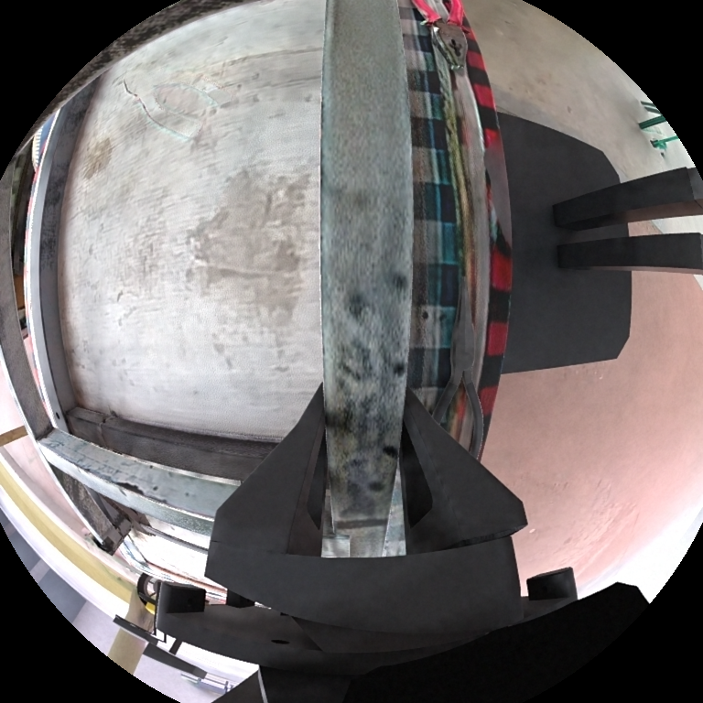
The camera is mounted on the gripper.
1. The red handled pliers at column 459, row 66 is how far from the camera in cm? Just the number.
11.2
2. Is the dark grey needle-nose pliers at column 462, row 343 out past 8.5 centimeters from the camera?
Yes.
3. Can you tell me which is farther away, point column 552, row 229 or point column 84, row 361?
point column 552, row 229
